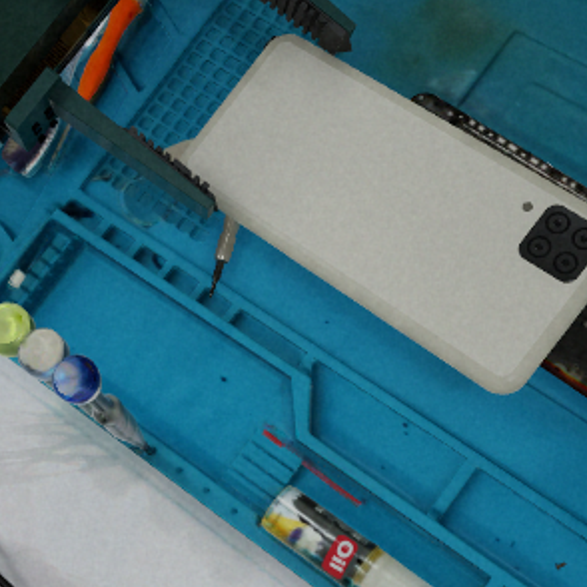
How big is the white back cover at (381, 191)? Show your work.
True size ≈ 16.5 cm
Opposite edges: (231, 91), (572, 319)
Apparent size = √((572 - 231)² + (319 - 91)²) = 410 px
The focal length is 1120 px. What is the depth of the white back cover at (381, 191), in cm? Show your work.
Distance = focal length × true size / apparent size = 1120 × 16.5 / 410 = 45.1 cm
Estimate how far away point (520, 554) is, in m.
0.456
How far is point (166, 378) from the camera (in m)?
0.506
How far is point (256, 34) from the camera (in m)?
0.545
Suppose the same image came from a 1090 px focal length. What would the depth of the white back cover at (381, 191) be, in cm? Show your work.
Distance = focal length × true size / apparent size = 1090 × 16.5 / 410 = 43.9 cm
